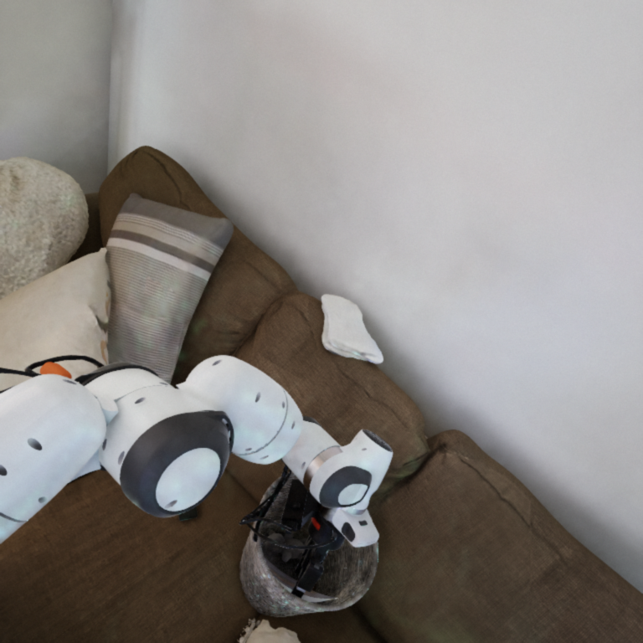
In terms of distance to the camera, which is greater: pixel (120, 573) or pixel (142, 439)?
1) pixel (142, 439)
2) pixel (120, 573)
2)

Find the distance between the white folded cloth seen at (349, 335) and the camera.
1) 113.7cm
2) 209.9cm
1)

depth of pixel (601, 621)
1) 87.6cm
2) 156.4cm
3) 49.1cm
1)

